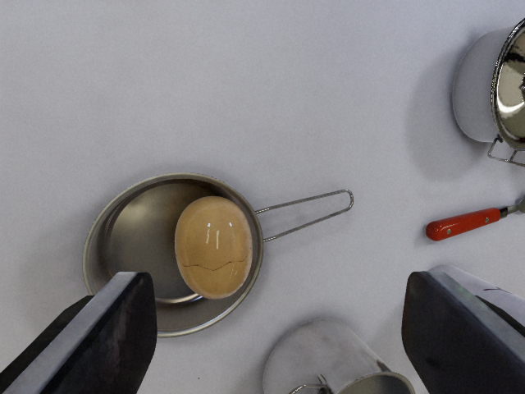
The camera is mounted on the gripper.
nearest to gripper (the brown egg seen at 230,284 | the small silver pot seen at 480,57): brown egg
the spot at pixel 399,339 left-right relation to gripper: right
fingertip plane to the fork seen at 463,225 (inches): 7.7
